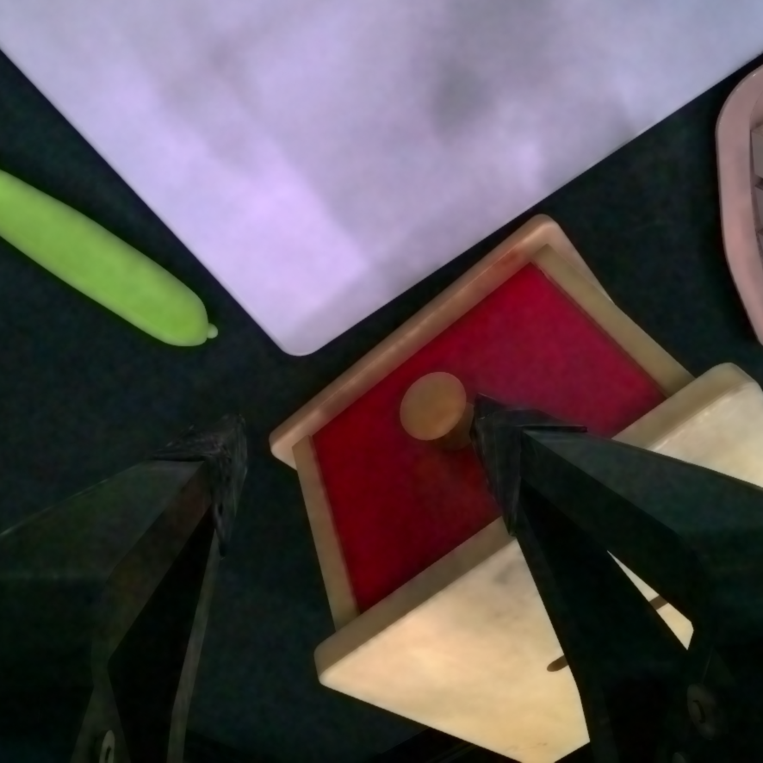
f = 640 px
Straight-line range from the fingertips to the pink tray at (735, 187): 0.193 meters.
The remaining forward travel before the fingers are even with the spot at pixel (443, 186) is 0.101 meters.
The fingertips will meet the spot at pixel (325, 40) after a gripper-frame move of 0.004 meters left, 0.073 meters up and 0.088 meters forward.
Aligning the claw with the spot at pixel (443, 186) in the gripper's frame takes 0.037 meters right and 0.024 meters up.
